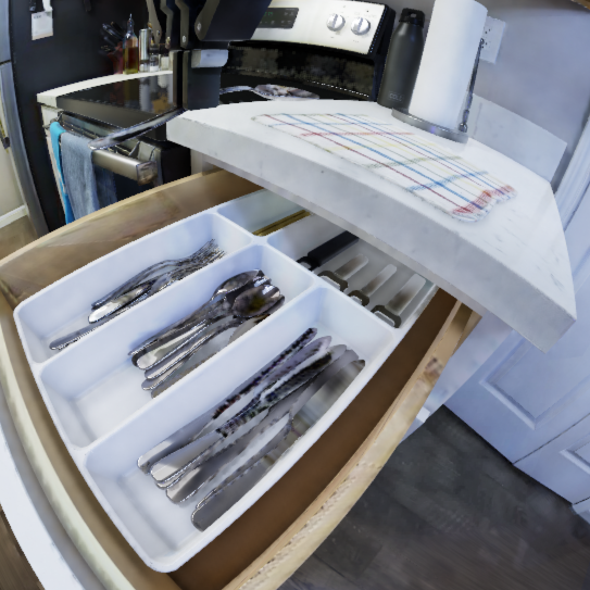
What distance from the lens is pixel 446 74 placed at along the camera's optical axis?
43.5 cm

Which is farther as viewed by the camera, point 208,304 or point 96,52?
point 96,52

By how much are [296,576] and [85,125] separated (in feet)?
4.269

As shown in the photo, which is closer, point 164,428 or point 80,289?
point 164,428

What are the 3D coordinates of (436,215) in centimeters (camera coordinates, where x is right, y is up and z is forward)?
(10.3, 5.8, 20.9)

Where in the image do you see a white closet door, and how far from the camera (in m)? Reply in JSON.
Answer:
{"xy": [580, 452], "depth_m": 0.682}

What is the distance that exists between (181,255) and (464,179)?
1.152 ft

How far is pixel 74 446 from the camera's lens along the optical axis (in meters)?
0.161

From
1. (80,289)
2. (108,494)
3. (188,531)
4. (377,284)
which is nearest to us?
(108,494)

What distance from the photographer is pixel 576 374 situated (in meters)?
0.651

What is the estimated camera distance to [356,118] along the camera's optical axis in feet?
1.378

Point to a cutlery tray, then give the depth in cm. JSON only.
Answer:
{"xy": [102, 449], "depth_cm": 16.9}

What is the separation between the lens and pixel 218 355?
237 millimetres

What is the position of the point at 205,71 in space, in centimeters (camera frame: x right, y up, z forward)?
(-4.9, 12.9, 14.2)

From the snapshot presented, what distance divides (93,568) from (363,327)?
29.1 centimetres

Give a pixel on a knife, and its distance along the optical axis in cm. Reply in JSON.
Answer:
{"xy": [270, 379], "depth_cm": 28.1}

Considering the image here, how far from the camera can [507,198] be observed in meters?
0.293

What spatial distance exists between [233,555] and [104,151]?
0.571 metres

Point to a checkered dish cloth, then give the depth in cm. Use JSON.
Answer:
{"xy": [367, 136], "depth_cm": 34.1}

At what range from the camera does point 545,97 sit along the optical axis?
45.9 cm

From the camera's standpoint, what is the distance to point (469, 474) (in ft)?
3.001
